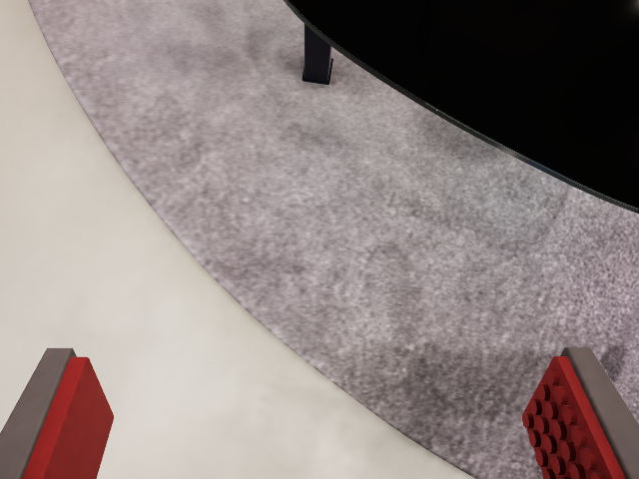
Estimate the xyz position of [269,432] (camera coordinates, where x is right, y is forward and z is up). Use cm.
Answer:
(-9.1, 92.2, -34.5)

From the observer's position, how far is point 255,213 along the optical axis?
0.968m

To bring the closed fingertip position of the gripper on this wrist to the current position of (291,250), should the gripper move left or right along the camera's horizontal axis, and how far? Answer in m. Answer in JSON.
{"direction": "left", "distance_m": 0.053}

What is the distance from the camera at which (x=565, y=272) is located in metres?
0.969

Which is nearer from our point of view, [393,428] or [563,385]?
[563,385]

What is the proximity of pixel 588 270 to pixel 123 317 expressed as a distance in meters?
0.859

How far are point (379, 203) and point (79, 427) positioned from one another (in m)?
0.907

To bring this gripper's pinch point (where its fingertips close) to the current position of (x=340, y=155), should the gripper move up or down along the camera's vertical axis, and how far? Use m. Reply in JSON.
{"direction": "up", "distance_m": 0.180}

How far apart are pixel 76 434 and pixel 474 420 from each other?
94.3 centimetres

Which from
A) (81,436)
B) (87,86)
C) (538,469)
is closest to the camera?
(81,436)

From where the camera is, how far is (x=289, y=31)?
1.018m

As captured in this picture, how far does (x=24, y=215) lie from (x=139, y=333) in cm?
31.9

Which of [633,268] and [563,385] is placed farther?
[633,268]

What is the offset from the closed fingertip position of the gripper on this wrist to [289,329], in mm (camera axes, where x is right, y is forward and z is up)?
(-55, 829, -144)

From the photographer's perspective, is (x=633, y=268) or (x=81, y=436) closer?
(x=81, y=436)

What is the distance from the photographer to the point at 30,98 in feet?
3.255

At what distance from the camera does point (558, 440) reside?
96mm

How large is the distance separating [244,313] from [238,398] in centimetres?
15.2

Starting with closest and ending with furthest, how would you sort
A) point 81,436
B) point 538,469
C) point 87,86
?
point 81,436, point 538,469, point 87,86

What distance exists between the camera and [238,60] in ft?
3.304

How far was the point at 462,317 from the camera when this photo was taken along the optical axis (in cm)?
95.3

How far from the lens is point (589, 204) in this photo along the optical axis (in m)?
0.987

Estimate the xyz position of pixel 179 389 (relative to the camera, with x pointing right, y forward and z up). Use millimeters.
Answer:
(-254, 927, -272)

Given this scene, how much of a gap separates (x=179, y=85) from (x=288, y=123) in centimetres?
22.6

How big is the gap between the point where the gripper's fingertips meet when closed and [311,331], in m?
0.843

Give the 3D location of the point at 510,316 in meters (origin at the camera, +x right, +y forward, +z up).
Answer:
(0.346, 0.955, -0.140)

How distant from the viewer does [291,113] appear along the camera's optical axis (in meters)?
0.996
